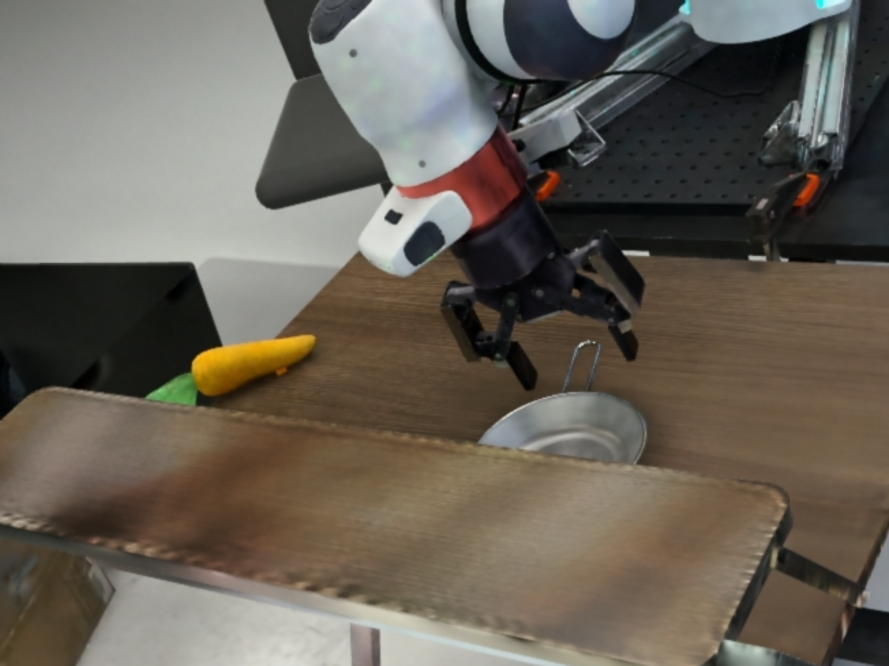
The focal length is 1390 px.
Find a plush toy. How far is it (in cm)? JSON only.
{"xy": [220, 376], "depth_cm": 124.0}
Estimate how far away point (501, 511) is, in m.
0.819
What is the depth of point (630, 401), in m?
1.086
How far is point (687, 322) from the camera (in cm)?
115.0
